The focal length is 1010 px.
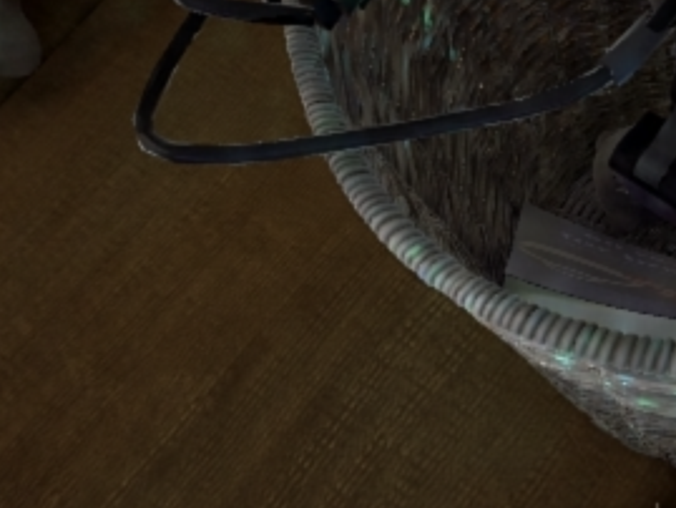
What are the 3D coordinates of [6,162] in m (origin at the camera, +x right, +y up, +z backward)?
(-0.206, 0.060, -0.686)

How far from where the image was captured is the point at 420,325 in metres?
0.531

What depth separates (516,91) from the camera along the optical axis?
0.476 metres

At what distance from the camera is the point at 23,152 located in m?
0.683

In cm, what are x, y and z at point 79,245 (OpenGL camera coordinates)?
(-14.9, 0.7, -63.4)

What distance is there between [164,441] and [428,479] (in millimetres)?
138

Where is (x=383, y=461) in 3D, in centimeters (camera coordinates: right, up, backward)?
(2.3, -10.1, -50.8)

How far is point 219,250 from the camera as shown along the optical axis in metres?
0.604

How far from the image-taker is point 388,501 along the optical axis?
0.499 meters

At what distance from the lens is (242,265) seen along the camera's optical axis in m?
0.589

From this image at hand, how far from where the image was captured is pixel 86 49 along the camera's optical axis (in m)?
0.719

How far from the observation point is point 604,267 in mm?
419

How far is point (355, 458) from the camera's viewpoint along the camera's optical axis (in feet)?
1.678
